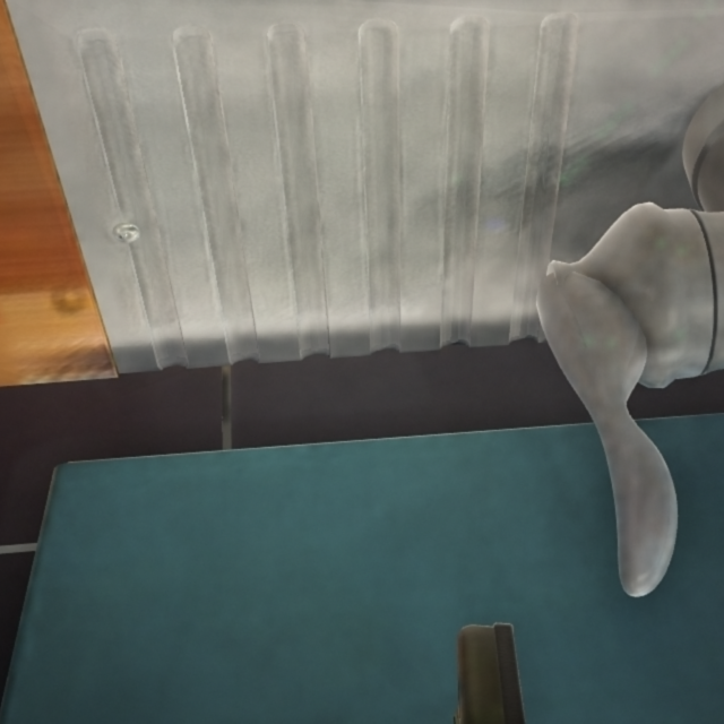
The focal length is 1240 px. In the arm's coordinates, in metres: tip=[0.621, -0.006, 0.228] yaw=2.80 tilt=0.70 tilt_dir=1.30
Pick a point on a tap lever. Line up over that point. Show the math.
Tap lever: pixel (595, 302)
Spot straight below the gripper: (527, 39)
Offset right in the picture ≈ 0.005 m
Offset up in the picture ≈ -0.021 m
Picture right, in the arm's axes = (cos(yaw), sin(yaw)) = (cos(2.80), sin(2.80)) = (-0.942, 0.335)
Picture up, in the arm's axes = (-sin(yaw), cos(yaw)) = (-0.335, -0.942)
Move = offset right × picture right + offset up × picture up = 0.005 × (-0.942, 0.335) + (-0.021) × (-0.335, -0.942) = (0.002, 0.021) m
Goal = tip + move = (0.621, -0.006) + (0.002, 0.021) = (0.623, 0.015) m
Length of the move = √(0.002² + 0.021²) = 0.021 m
Already lined up (within 0.02 m)? 0.021 ≥ 0.02, so no
